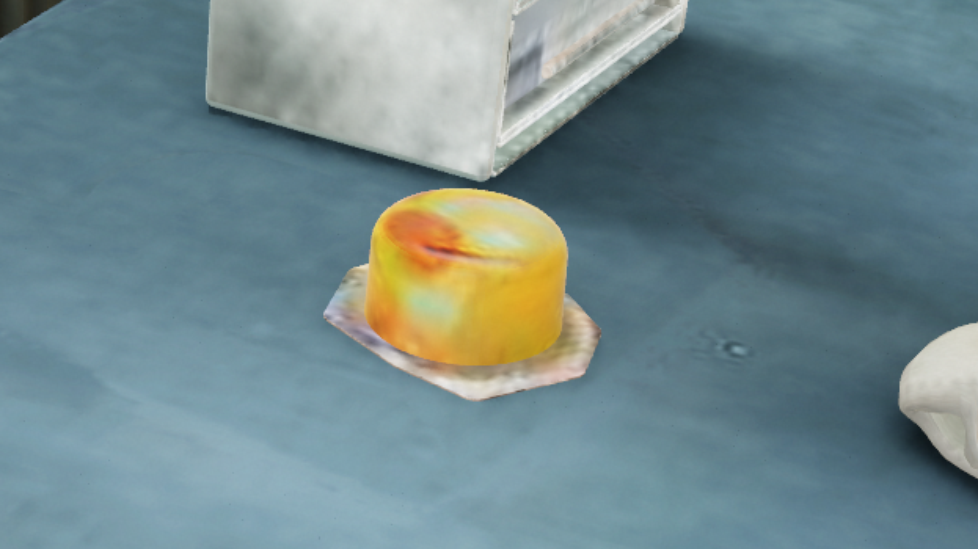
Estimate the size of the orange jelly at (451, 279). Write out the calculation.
Real size: about 8.4 cm
Opposite edges: (372, 234), (590, 359)
Size in pixels = sqrt((590 - 372)^2 + (359 - 234)^2) = 251 px
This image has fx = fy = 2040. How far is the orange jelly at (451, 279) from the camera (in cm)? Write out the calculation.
Distance = focal length * real size / size in pixels = 2040 * 8.4 / 251 = 68.3 cm
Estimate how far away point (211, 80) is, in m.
0.826
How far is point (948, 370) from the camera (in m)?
0.634
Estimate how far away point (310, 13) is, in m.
0.791
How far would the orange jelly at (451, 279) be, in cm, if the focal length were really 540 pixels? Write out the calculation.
Distance = focal length * real size / size in pixels = 540 * 8.4 / 251 = 18.1 cm
